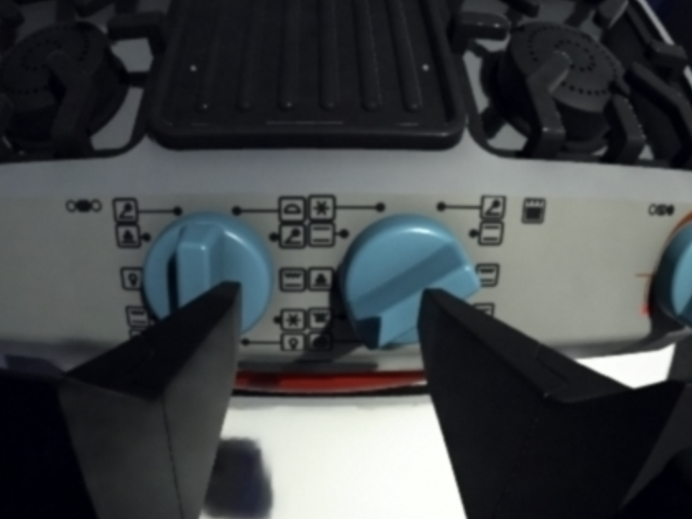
Along the camera's viewing axis, the spot at pixel [424, 277] is 0.14m out.
As the crow flies, the spot at pixel [570, 350] to the spot at pixel [285, 129] is 0.13m.
The spot at pixel [112, 73] and the spot at pixel [645, 491] are 0.22m apart.
Looking through the camera, the spot at pixel [112, 73] is about 0.19m away.
Of the spot at pixel [511, 114] and the spot at pixel [645, 491], the camera is farther from the spot at pixel [511, 114].
